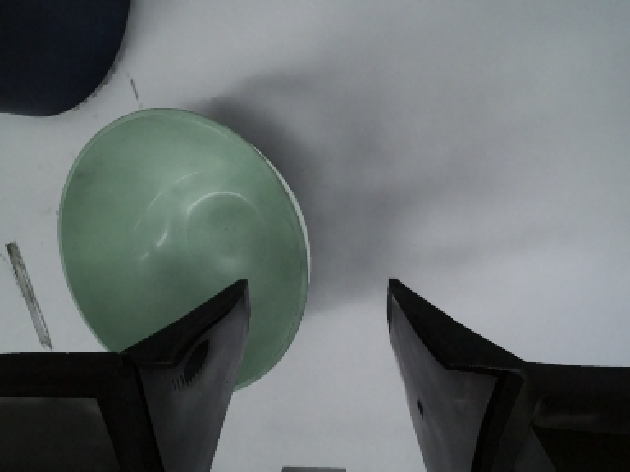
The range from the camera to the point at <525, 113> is 167 mm.
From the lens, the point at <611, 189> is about 163 mm away.
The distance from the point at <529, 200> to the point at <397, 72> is 85 mm.
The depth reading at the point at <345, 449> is 226 mm.
